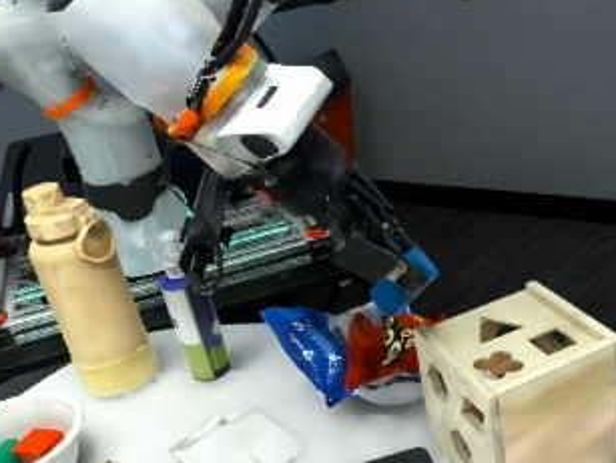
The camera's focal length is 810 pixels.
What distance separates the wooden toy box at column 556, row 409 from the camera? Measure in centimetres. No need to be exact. around 68 cm
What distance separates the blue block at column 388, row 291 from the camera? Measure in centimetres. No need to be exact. around 71 cm
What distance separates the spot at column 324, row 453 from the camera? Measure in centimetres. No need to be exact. around 84 cm
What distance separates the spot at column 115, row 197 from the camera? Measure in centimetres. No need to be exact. around 118 cm
